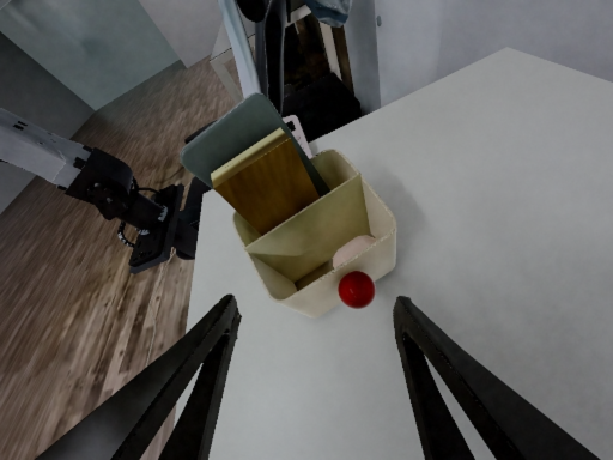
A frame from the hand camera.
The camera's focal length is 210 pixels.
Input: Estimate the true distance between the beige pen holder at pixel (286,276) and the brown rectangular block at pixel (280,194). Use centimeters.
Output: 10.9 centimeters
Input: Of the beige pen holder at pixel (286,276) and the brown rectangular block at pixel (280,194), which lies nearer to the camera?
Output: The brown rectangular block
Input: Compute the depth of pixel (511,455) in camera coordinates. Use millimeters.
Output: 42 millimeters
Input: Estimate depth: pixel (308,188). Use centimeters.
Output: 17.5 centimeters
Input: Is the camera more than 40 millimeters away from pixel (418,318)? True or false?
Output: True
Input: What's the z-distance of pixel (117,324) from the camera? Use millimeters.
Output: 1447 millimeters
